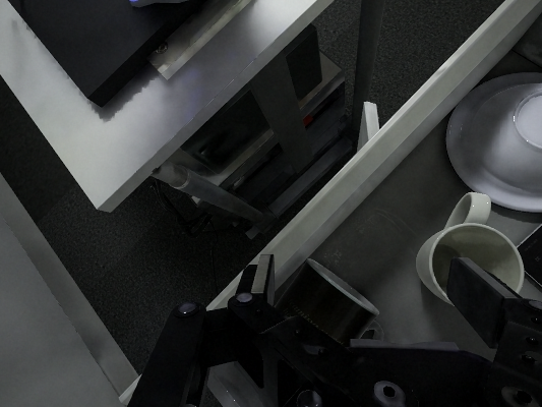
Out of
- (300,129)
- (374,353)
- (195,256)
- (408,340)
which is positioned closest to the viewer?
(374,353)

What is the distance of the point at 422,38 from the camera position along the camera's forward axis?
1108 mm

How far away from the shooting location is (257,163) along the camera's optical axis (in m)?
0.901

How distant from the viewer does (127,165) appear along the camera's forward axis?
39.3 centimetres

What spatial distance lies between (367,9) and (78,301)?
1.306 m

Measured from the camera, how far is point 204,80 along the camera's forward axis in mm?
392

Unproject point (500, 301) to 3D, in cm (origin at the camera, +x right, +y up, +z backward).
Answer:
(8.4, -3.6, -10.8)

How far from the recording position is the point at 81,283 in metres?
1.241

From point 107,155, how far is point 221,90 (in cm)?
16.9

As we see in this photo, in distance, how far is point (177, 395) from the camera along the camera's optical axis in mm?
72

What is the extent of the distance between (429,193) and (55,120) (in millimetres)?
500

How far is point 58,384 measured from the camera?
2.921 ft

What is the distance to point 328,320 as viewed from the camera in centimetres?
27.3

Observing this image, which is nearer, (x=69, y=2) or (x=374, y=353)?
(x=374, y=353)

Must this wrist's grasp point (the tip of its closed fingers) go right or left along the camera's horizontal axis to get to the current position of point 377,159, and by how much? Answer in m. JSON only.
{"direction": "right", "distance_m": 0.044}

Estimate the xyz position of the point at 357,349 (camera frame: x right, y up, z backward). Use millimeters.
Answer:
(24, -40, -84)

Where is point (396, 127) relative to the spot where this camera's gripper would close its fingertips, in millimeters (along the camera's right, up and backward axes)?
(58, 93, -84)

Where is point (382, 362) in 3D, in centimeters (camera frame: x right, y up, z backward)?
(2.9, -4.2, -7.9)

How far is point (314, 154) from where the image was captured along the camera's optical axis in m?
1.010

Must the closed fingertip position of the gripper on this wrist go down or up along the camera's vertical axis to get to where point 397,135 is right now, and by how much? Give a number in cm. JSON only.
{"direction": "up", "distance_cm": 8.7}

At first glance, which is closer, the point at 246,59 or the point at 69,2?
the point at 246,59

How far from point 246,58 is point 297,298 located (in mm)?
293

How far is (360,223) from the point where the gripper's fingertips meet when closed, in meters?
0.213

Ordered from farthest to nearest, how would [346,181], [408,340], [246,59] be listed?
[246,59] → [408,340] → [346,181]

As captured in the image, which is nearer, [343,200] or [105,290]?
[343,200]

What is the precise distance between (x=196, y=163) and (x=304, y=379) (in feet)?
2.647

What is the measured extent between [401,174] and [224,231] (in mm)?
859
